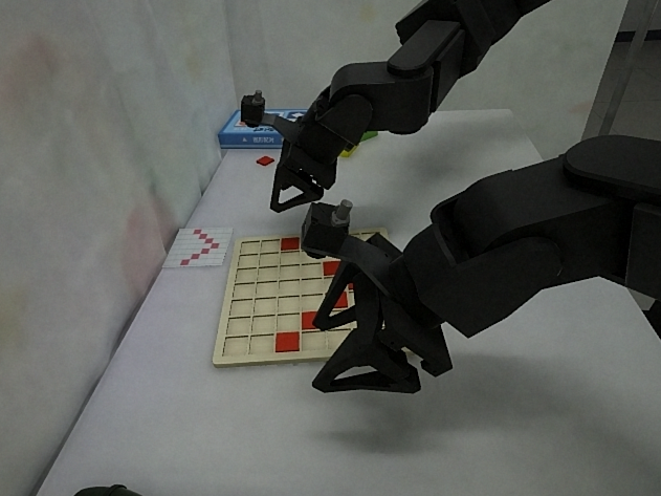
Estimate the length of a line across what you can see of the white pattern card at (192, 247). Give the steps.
True size ≈ 8.7 cm
Edge pixels: (170, 248), (228, 246)
Size in pixels = √((228 − 170)² + (248 − 246)²) = 58 px
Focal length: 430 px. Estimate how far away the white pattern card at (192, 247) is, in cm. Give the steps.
Depth = focal length × true size ÷ size in pixels = 430 × 8.7 ÷ 58 = 64.5 cm
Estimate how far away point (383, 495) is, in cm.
35.7
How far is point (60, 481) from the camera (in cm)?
38.6
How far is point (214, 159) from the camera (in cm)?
83.6
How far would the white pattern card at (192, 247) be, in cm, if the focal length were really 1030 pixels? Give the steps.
Depth = focal length × true size ÷ size in pixels = 1030 × 8.7 ÷ 58 = 154.5 cm
